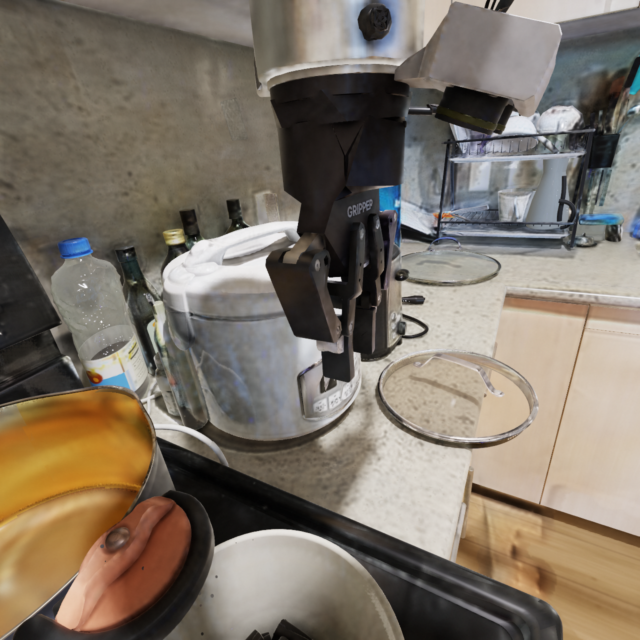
**Question:** Work out which of the clear bottle @ (90,290) and the point at (513,289) is closer to the camera.
**Answer:** clear bottle @ (90,290)

**Question:** Check: the point at (119,468) nearer than 69 cm to camera?
**Answer:** Yes

**Question:** Is the distance from the camera to the glass pot lid @ (459,383) smaller than the distance from the camera to the point at (536,589)?
**Answer:** Yes

**Question:** Which sits in front relative to the camera, the point at (345,427) or the point at (399,581)?
**Answer:** point at (399,581)

**Question:** Depth-wise, which is further back, the point at (289,399) or the point at (309,30)?
**Answer:** point at (289,399)

